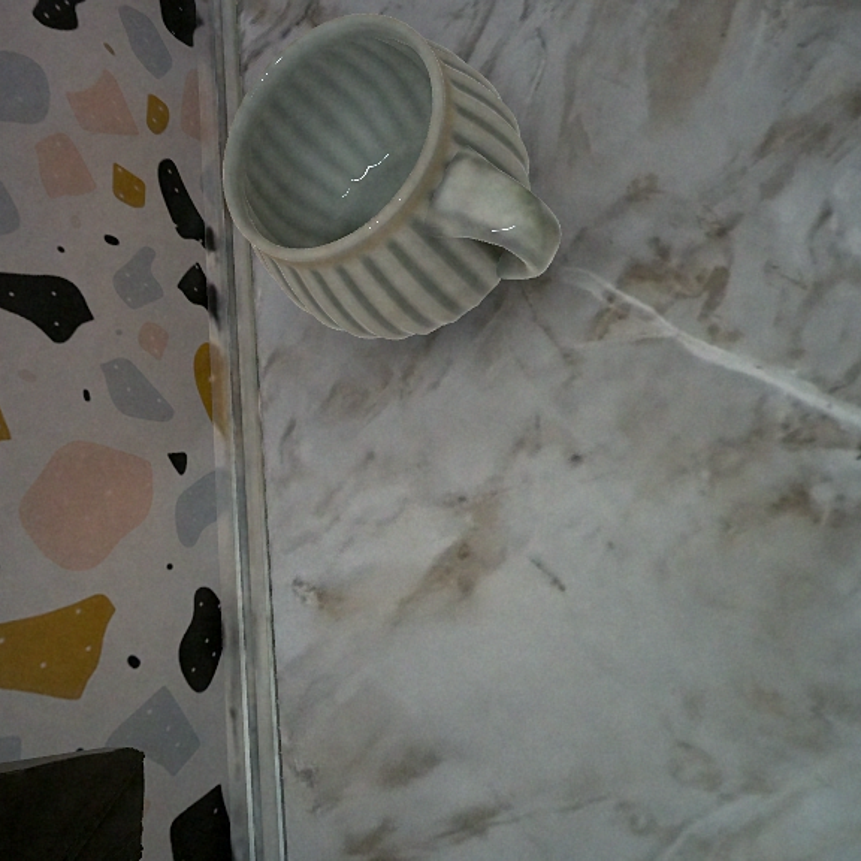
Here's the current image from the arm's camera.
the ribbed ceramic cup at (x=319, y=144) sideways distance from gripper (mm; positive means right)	-80
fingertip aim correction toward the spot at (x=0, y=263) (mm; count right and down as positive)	(-220, -115)
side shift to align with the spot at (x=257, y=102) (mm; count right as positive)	-90
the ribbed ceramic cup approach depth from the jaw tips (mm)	183
